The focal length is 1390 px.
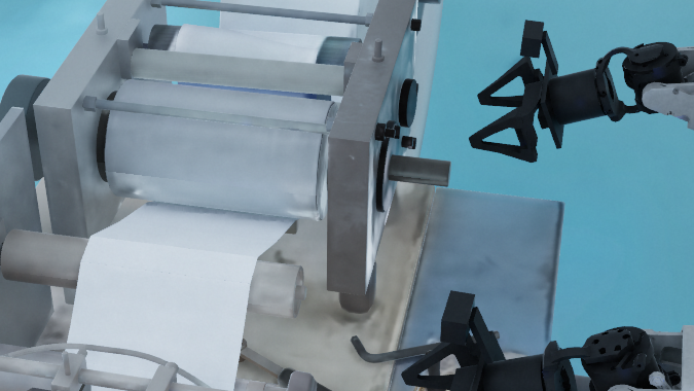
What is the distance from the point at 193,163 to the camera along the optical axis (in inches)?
58.82

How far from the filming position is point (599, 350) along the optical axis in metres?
1.18

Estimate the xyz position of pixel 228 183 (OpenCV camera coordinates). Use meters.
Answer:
(-0.127, -0.013, 1.497)

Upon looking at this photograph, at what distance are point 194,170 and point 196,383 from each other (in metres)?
0.32

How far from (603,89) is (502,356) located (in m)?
0.44

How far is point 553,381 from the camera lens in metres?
1.20

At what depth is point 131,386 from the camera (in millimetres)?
1137

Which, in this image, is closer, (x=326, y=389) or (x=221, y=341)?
(x=221, y=341)

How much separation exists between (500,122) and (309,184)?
26.2cm

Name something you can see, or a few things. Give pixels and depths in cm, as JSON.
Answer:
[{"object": "curved grey cable", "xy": [160, 361], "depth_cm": 125.0}, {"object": "dark grey hex key", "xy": [405, 353], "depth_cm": 153.0}]

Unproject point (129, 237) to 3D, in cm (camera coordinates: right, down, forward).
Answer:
(-21.8, 4.2, 138.8)

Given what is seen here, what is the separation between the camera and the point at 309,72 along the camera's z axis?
1539mm

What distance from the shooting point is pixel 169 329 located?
4.378 feet

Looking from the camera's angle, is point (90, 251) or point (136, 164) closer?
point (90, 251)

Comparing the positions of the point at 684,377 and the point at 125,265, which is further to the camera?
the point at 125,265

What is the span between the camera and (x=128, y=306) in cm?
134.4

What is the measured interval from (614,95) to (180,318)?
610 millimetres

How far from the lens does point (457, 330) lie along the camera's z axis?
1196 mm
